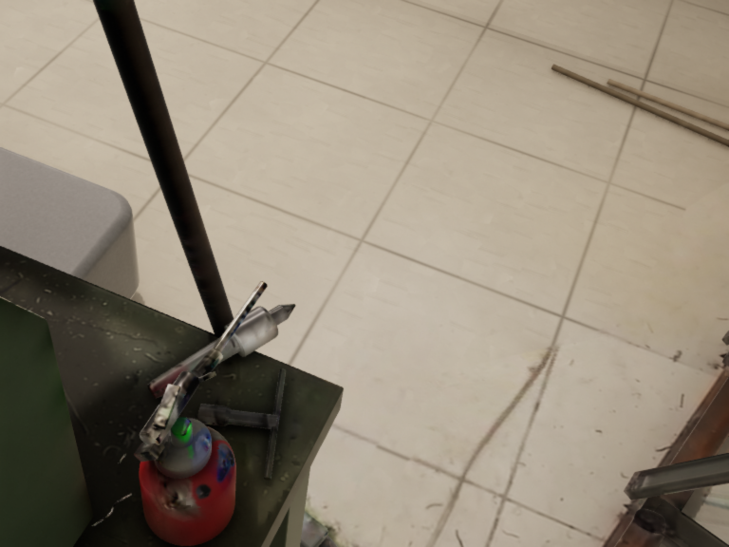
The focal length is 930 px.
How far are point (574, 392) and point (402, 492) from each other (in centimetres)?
39.9

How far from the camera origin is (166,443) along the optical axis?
604 millimetres

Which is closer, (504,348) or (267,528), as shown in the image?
(267,528)

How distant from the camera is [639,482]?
1.534 meters

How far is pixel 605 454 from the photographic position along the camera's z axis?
1.668m

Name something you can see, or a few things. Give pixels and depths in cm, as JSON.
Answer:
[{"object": "red oil can", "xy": [178, 506], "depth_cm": 60.8}]

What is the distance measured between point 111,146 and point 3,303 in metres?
1.688

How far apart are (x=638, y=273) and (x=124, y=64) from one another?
1.650 metres

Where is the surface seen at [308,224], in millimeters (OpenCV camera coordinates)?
(-116, -102, 1955)

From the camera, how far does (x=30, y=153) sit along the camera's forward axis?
2.001 m

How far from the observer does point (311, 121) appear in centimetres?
217.1

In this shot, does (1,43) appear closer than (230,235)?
No

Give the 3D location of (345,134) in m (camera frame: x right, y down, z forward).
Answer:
(-0.043, -0.320, 2.154)

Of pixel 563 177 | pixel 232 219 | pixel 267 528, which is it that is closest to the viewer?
pixel 267 528

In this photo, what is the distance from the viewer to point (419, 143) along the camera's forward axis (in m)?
2.160

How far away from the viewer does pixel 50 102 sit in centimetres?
211.4

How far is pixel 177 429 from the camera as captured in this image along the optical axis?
592mm

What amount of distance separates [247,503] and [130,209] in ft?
3.316
